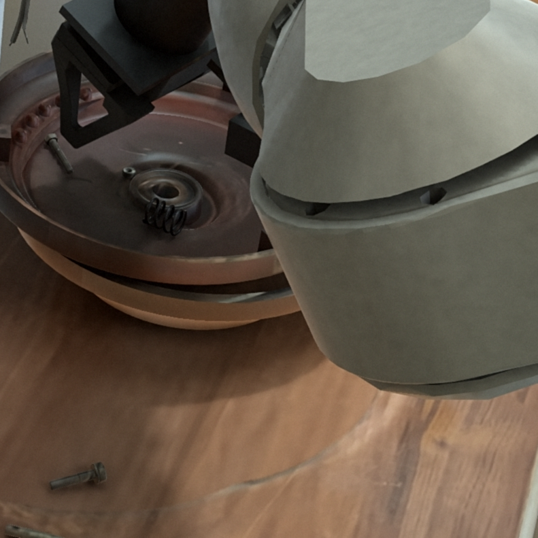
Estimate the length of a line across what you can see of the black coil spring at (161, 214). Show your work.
Real span: about 2.5 cm
Opposite edges: (146, 208), (184, 225)
Span in pixels = sqrt((184 - 146)^2 + (225 - 208)^2) = 42 px
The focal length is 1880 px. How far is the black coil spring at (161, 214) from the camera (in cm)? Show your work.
Distance = focal length * real span / span in pixels = 1880 * 2.5 / 42 = 111.9 cm
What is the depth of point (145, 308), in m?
1.034
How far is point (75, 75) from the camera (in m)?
1.069
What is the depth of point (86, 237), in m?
1.018
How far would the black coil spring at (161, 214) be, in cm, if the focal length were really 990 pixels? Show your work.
Distance = focal length * real span / span in pixels = 990 * 2.5 / 42 = 58.9 cm
